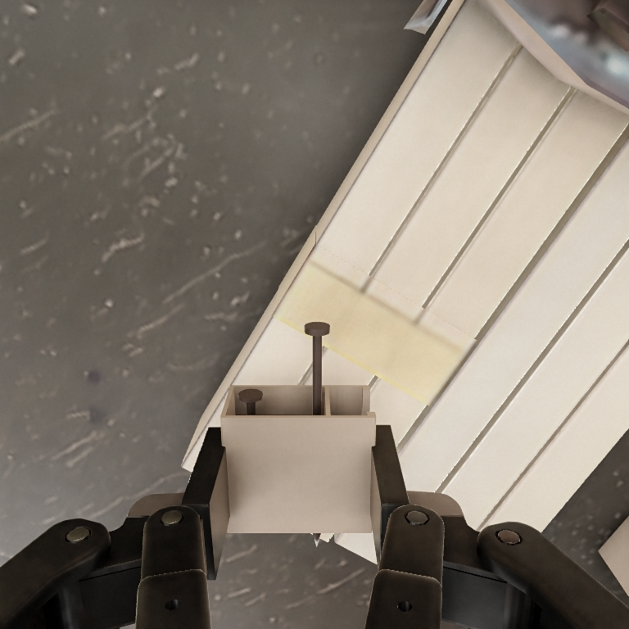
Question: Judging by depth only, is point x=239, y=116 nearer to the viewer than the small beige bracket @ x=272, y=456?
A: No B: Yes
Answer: A

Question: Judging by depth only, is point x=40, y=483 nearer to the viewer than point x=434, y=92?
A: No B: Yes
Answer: A

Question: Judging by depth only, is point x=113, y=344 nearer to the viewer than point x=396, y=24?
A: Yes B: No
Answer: B

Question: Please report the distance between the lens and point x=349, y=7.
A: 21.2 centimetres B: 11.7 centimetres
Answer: A

